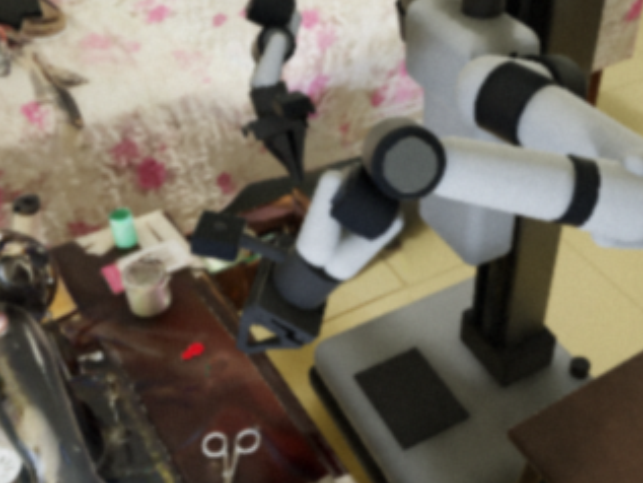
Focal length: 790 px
Seen from the camera, the round off-white container at pixel [163, 301] lies at a depth of 98.9 cm.
Seen from the camera, of the spot at [481, 23] and the spot at [179, 80] the further one is the spot at [179, 80].
The small silver scissors at pixel [230, 473] is more remote from the camera than the black sewing machine at pixel [31, 402] by 13.5 cm.
From the lens, the spot at [607, 425] is about 121.6 cm away.
